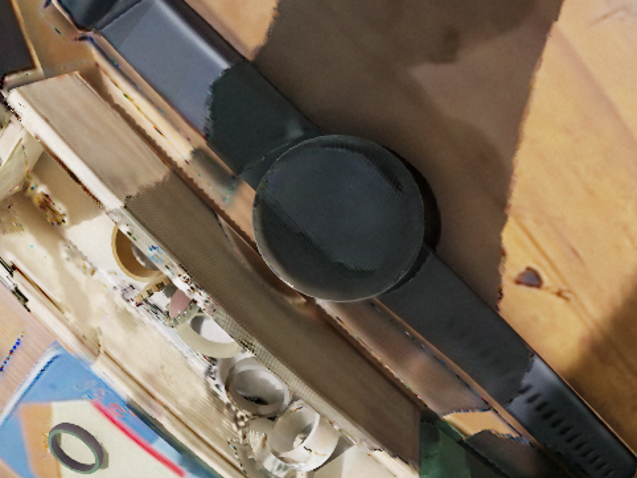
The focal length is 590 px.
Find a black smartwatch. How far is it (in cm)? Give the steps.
Pixel: (366, 231)
Opposite edges: (280, 278), (388, 151)
Span in pixels = √((388 − 280)² + (278 − 151)²) = 167 px
True span ≈ 4.5 cm
Distance from the camera = focal length × true span ÷ span in pixels = 590 × 4.5 ÷ 167 = 15.9 cm
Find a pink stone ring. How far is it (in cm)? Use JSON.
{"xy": [181, 303], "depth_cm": 16.2}
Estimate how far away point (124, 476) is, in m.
0.186
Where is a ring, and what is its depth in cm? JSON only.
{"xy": [317, 446], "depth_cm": 16.6}
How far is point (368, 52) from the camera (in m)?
0.149
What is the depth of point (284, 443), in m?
0.180
